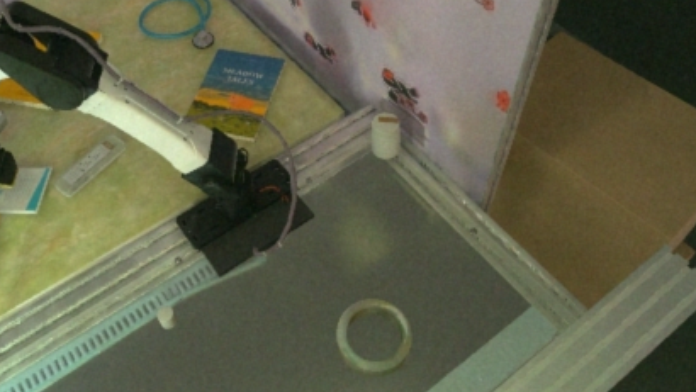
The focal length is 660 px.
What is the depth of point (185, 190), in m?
1.12
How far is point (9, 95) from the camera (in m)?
1.26
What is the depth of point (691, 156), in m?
1.12
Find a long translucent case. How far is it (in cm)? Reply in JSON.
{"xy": [63, 184], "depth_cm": 112.1}
